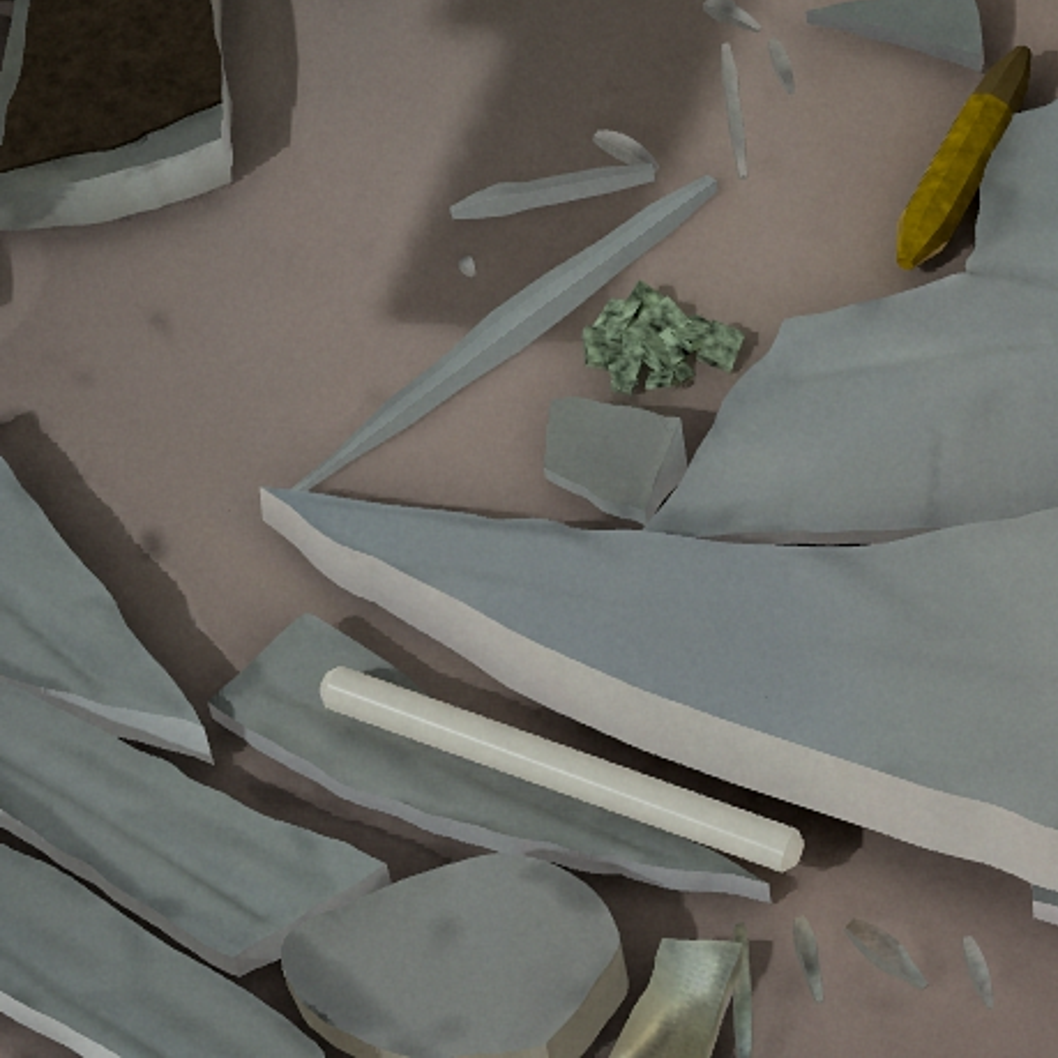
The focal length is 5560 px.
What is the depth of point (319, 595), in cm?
89.1
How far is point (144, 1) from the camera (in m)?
0.96
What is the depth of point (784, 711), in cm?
85.0
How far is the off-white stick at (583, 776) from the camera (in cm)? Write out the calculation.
Real size ≈ 8.0 cm
Endpoints: (322, 682), (801, 855)
Size in pixels = sqrt((801 - 322)^2 + (855 - 682)^2) = 509 px
Depth = focal length * real size / size in pixels = 5560 * 8.0 / 509 = 87.4 cm
